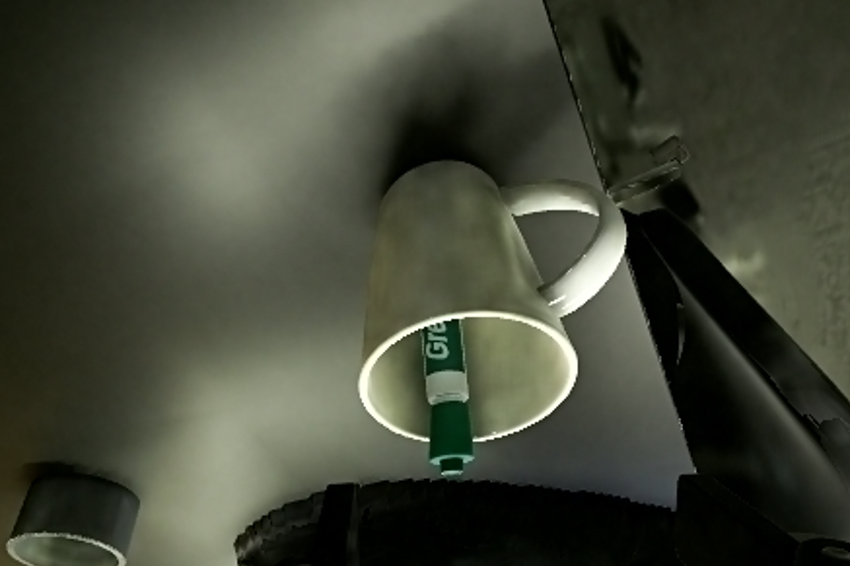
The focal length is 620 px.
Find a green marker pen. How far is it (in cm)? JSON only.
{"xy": [436, 368], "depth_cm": 26.1}
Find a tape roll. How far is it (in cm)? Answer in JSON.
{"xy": [88, 533], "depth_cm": 47.8}
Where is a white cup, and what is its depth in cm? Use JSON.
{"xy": [438, 275], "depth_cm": 22.1}
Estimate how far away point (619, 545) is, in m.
0.54
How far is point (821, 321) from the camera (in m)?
1.46
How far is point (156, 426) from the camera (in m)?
0.45
